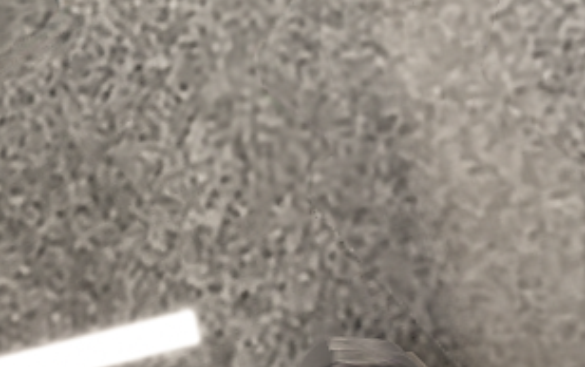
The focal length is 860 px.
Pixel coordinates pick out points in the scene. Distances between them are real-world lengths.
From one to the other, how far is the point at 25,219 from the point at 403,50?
117 millimetres

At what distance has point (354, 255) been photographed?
0.777ft

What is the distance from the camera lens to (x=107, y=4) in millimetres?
254

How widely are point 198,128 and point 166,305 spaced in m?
0.051

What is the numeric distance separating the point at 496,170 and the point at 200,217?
8.4cm

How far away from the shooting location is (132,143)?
245mm

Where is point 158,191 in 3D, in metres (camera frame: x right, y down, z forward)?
(-0.038, 0.002, 0.242)

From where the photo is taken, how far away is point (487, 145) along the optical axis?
24.1 centimetres

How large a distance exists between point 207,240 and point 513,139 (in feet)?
0.297

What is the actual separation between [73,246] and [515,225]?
0.405 feet

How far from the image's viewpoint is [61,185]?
0.244 meters

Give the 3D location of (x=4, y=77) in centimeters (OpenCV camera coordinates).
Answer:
(-8.3, -3.0, 25.0)

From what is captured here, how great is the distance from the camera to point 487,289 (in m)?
0.234

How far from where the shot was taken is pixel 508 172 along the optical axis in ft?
0.786

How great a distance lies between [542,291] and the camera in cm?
23.3

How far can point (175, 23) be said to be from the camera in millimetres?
252

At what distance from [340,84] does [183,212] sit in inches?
2.27

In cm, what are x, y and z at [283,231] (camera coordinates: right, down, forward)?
(-0.2, 1.3, 23.9)
